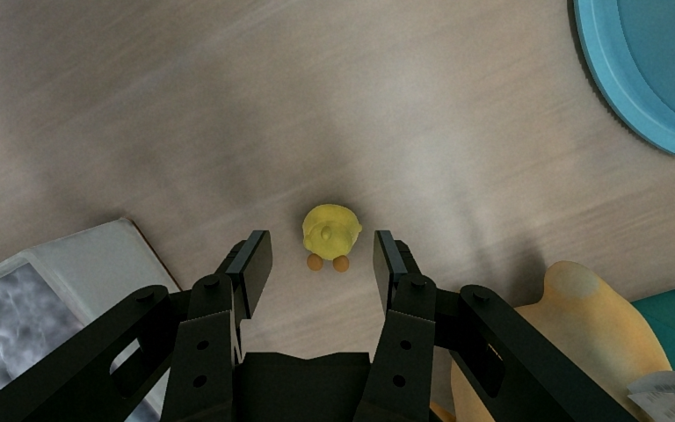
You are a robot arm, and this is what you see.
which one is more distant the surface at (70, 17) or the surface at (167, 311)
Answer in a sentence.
In terms of distance to the camera, between the surface at (70, 17) and the surface at (167, 311) the larger belongs to the surface at (70, 17).
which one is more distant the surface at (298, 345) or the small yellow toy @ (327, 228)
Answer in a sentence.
In terms of distance to the camera, between the surface at (298, 345) and the small yellow toy @ (327, 228) the larger belongs to the surface at (298, 345).
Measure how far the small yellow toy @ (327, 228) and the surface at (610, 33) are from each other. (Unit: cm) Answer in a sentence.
The segment joining the small yellow toy @ (327, 228) and the surface at (610, 33) has a length of 17.7 cm.
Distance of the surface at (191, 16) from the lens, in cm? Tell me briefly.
The surface at (191, 16) sits 14.3 cm from the camera.
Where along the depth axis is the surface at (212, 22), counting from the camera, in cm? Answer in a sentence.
Relative to the camera, the surface at (212, 22) sits at a depth of 14.4 cm.
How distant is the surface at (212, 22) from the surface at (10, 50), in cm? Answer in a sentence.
The real-world distance between the surface at (10, 50) and the surface at (212, 22) is approximately 11.7 cm.
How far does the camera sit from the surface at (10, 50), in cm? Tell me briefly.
The surface at (10, 50) is at a depth of 15.0 cm.
